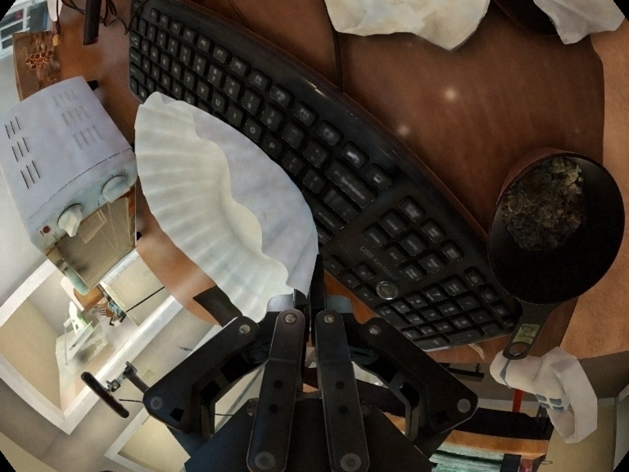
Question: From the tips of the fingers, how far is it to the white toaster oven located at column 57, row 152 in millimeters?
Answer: 348 millimeters

